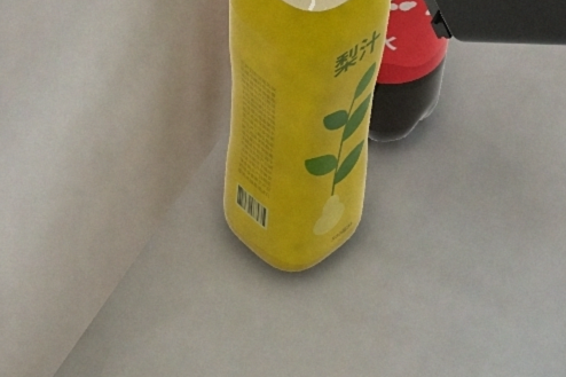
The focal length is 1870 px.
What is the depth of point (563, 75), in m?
0.95
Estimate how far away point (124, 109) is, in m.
0.76
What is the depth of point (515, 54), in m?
0.95
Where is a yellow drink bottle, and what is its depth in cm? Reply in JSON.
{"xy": [270, 182], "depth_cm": 80.6}
